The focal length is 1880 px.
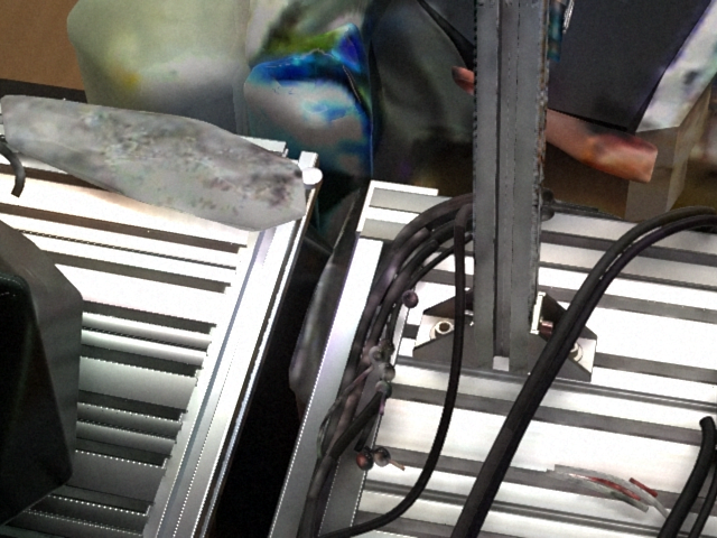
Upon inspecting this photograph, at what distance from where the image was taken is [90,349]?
1059 mm

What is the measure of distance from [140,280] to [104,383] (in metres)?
0.074

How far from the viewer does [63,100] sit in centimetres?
117.1

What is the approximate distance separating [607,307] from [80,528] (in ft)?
0.999

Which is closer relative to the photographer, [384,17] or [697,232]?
[697,232]

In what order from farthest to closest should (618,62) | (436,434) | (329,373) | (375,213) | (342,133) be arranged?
(618,62) > (342,133) > (375,213) > (329,373) > (436,434)

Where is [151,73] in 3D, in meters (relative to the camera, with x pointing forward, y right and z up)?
(1.456, -0.160, 0.151)

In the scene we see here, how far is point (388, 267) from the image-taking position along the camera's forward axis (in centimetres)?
101.3

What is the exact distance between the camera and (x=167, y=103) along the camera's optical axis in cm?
146.3

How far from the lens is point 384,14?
5.124ft

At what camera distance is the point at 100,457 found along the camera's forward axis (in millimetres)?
1009

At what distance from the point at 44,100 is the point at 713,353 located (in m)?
0.447

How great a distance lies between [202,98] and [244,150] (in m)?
0.350

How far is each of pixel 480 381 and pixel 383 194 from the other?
0.459 feet

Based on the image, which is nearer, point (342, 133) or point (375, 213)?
point (375, 213)

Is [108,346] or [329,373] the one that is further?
[108,346]

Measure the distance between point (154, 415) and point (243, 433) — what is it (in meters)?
0.566

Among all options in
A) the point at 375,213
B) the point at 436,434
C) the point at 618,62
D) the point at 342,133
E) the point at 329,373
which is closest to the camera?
the point at 436,434

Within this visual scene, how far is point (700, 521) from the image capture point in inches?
35.61

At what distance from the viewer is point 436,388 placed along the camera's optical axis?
0.977 meters

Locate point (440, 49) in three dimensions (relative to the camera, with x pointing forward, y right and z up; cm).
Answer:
(153.5, 6.7, 17.9)

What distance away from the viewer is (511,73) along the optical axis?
0.824 m

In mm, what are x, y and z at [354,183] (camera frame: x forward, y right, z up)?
(1443, -3, 66)
